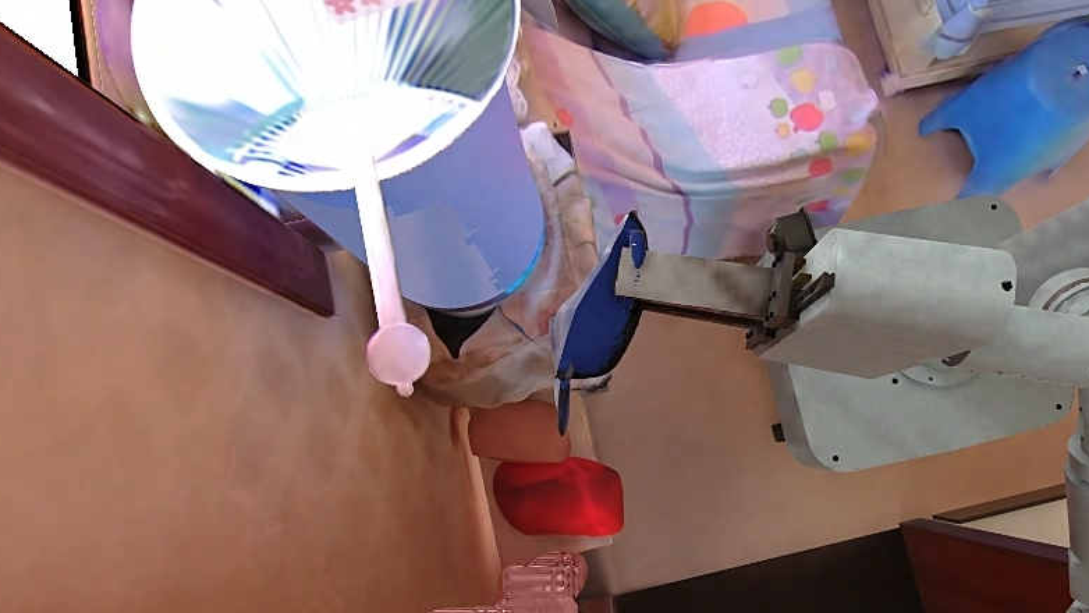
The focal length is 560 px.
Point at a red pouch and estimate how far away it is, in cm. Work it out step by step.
Pixel: (532, 505)
Endpoints: (494, 496), (623, 496)
Apparent size = 623 - 494 = 129 px
Real size ≈ 21.6 cm
Depth = focal length * real size / apparent size = 560 * 21.6 / 129 = 93.8 cm
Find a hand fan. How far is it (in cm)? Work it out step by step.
Pixel: (380, 42)
Endpoints: (132, 55), (452, 142)
Apparent size = sqrt((452 - 132)^2 + (142 - 55)^2) = 332 px
Real size ≈ 23.8 cm
Depth = focal length * real size / apparent size = 560 * 23.8 / 332 = 40.1 cm
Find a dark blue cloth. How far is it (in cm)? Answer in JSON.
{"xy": [593, 337], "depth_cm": 33.8}
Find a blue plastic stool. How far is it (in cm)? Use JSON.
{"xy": [1006, 120], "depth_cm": 134.4}
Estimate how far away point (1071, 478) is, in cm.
43.6
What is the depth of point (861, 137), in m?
1.005
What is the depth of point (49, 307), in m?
0.274
